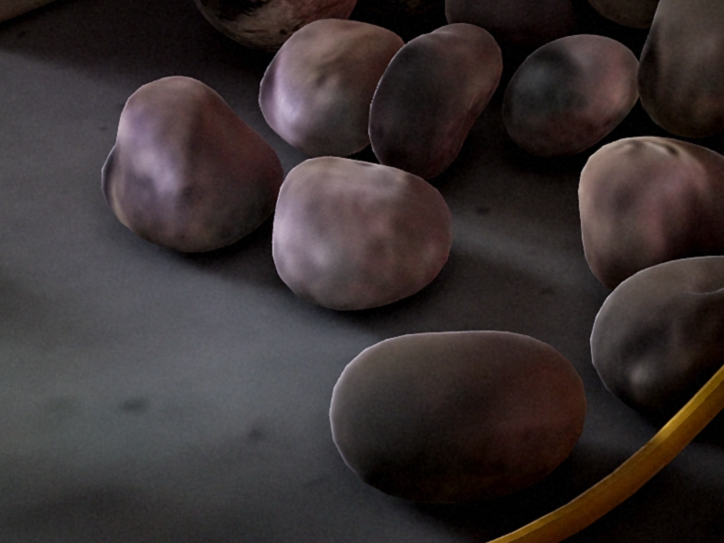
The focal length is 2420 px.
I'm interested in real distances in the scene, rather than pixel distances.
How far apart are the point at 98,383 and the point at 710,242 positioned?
13.6 cm

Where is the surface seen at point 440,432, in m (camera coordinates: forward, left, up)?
(0.457, -0.015, -0.030)

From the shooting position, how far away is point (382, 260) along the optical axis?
521mm

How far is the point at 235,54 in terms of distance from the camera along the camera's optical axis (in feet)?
2.108

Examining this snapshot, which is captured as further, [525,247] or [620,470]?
[525,247]

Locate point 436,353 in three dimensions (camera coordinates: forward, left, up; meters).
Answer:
(0.466, -0.014, -0.016)

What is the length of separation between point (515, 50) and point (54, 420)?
169 mm

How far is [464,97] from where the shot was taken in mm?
565

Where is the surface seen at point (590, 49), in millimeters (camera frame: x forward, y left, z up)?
(570, -54, 52)

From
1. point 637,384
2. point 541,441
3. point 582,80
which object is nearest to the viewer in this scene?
point 541,441

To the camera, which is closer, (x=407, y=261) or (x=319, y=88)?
(x=407, y=261)

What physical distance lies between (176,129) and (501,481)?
129mm

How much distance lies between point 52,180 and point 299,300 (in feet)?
0.274

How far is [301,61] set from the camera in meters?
0.589

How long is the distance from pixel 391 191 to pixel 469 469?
9.5 cm

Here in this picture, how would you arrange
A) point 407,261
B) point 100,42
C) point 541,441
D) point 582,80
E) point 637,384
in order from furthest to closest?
point 100,42
point 582,80
point 407,261
point 637,384
point 541,441

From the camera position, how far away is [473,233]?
0.563 m

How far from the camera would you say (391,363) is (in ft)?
1.536

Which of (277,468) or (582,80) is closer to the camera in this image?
(277,468)

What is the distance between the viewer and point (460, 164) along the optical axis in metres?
0.590

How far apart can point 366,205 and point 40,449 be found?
0.089m

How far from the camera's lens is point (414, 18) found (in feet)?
2.157

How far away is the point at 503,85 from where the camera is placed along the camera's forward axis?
624 mm
